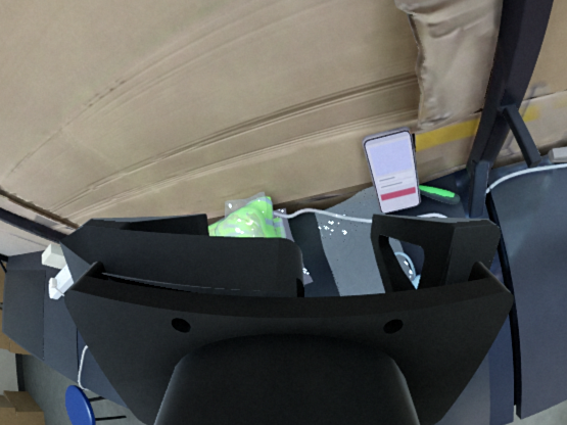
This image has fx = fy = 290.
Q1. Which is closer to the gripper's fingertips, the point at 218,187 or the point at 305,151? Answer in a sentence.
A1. Of the point at 218,187 and the point at 305,151, the fingers are closer to the point at 305,151.

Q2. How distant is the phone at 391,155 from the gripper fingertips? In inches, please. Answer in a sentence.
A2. The separation between the fingertips and the phone at 391,155 measures 12 in.

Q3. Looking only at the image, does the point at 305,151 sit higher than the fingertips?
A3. Yes.

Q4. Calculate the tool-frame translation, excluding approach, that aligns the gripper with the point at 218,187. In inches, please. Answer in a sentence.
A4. The alignment correction needed for the point at 218,187 in the gripper frame is 5 in left and 4 in down.

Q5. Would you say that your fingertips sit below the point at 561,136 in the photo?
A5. Yes.

